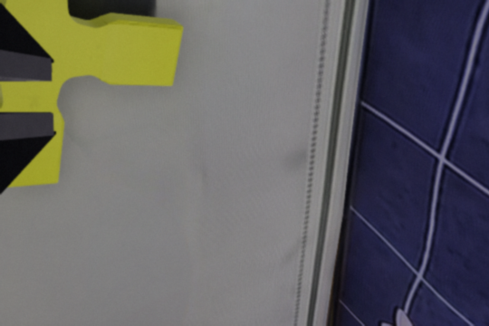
Q1. Do we move right or left to line up with the point at (397, 116)? Tell me briefly.
A1. Going by the photo, right.

Q2. Say how far the tool tip is from the point at (49, 106). Tell me briefly.
A2. Approximately 96 millimetres.

Q3. Suppose you drive the end effector forward by 340 millimetres. Would you still come up short of the point at (397, 116)? Reply YES or NO.
A3. NO.

